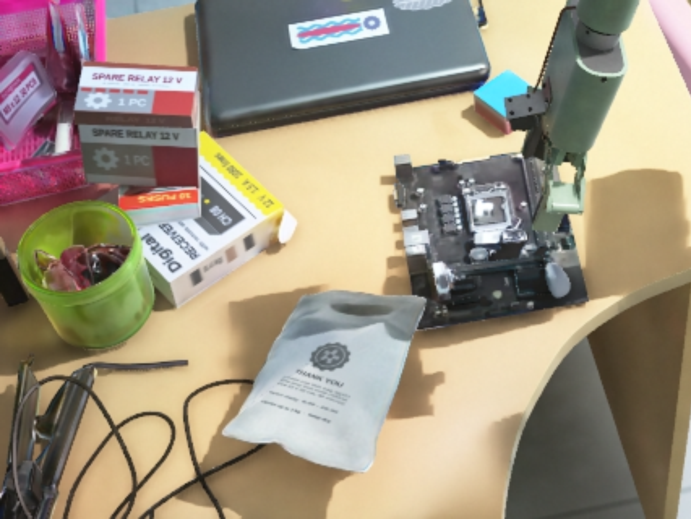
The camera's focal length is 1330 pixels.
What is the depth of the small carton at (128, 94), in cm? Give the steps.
Actual size ≈ 12.2 cm
Endpoints: (78, 92), (197, 99)
Size in the image = √((197 − 78)² + (99 − 92)²) = 119 px
Depth = focal length × actual size / size in the image = 1330 × 12.2 / 119 = 136.4 cm
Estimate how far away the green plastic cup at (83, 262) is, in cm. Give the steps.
Actual size ≈ 15.6 cm
Endpoints: (56, 207), (123, 342)
Size in the image = √((123 − 56)² + (342 − 207)²) = 151 px
Depth = focal length × actual size / size in the image = 1330 × 15.6 / 151 = 137.4 cm
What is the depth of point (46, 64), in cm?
162.5
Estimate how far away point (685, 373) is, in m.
1.61
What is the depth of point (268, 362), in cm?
126.8
